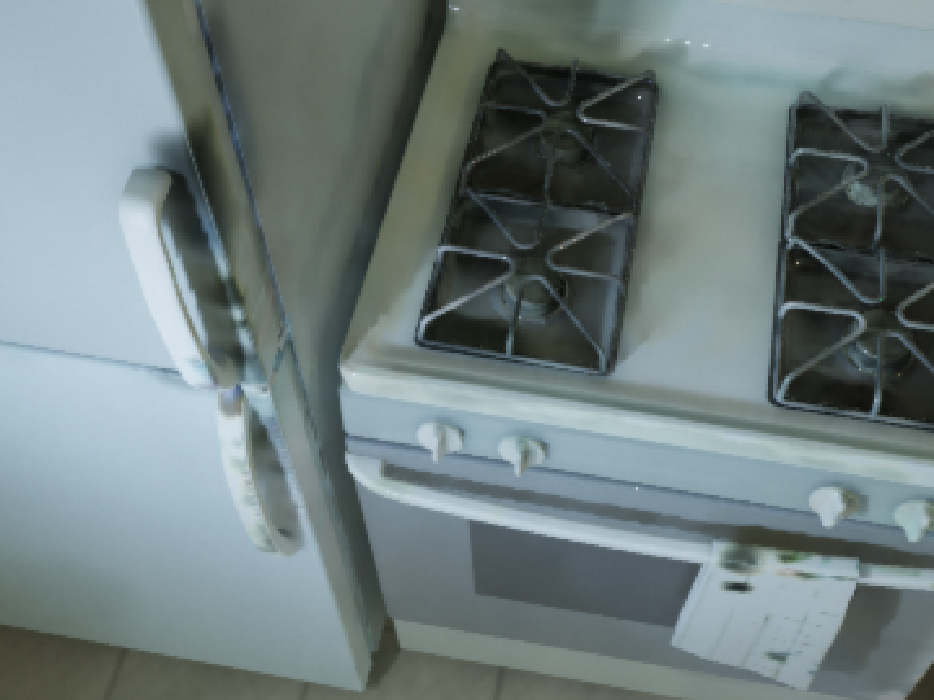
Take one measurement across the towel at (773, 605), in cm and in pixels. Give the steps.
Real span ≈ 17.4 cm
Edge pixels: (695, 580), (840, 627)
Span in the image = sqrt((840 - 695)^2 + (627 - 580)^2) = 152 px
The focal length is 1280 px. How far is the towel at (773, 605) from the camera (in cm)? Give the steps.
Depth = focal length * real span / span in the image = 1280 * 17.4 / 152 = 146.5 cm
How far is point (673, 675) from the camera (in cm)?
193.3
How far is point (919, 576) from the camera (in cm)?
140.1
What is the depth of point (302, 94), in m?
1.213
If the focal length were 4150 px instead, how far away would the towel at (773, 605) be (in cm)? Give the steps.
Depth = focal length * real span / span in the image = 4150 * 17.4 / 152 = 475.1 cm
